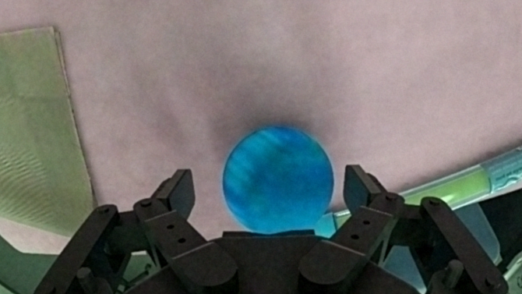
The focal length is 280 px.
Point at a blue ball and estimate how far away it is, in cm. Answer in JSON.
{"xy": [268, 187], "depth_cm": 12.7}
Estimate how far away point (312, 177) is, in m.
0.13
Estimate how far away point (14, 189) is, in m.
0.20
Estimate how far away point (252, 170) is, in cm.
13.1
